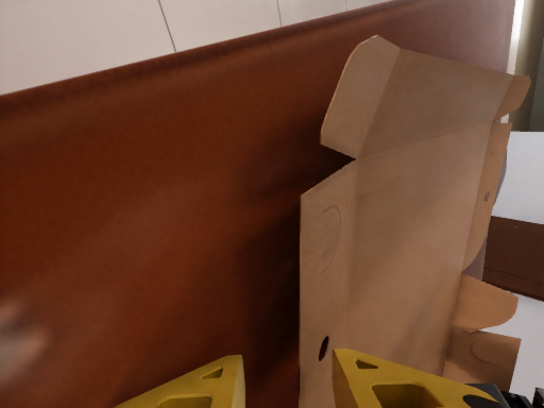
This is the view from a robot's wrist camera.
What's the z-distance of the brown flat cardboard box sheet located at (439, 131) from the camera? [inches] 6.0 inches
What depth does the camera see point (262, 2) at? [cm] 94.4 centimetres
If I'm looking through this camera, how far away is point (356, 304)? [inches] 5.0 inches
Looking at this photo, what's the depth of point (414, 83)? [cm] 10.8 centimetres
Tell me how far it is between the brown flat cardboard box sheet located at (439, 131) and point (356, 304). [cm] 9.1 centimetres
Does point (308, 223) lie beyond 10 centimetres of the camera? no
